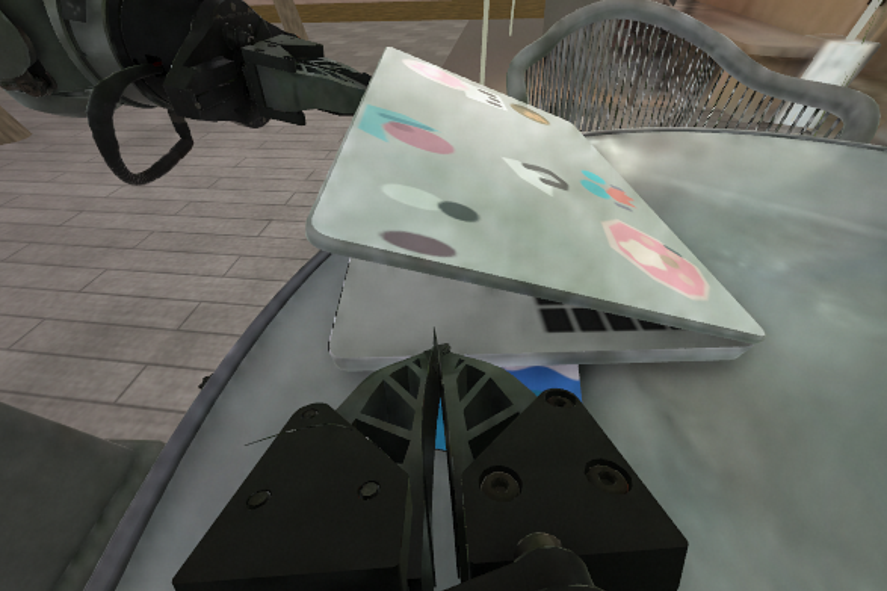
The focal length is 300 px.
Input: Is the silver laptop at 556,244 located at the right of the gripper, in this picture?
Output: yes
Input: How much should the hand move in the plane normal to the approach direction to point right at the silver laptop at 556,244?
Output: The in-plane displacement from the gripper axis to the silver laptop at 556,244 amounts to 5.5 centimetres to the right and 3.9 centimetres up.
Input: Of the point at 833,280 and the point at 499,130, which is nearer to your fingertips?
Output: Of the point at 833,280 and the point at 499,130, the one closer to the gripper's fingertips is the point at 499,130.
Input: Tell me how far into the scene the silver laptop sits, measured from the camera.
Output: The distance between the lens and the silver laptop is 14.0 centimetres.
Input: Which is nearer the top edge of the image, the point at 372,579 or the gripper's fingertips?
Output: The gripper's fingertips are closer to the top edge than the point at 372,579.
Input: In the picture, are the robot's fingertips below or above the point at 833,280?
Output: The robot's fingertips appear below the point at 833,280 in the picture.
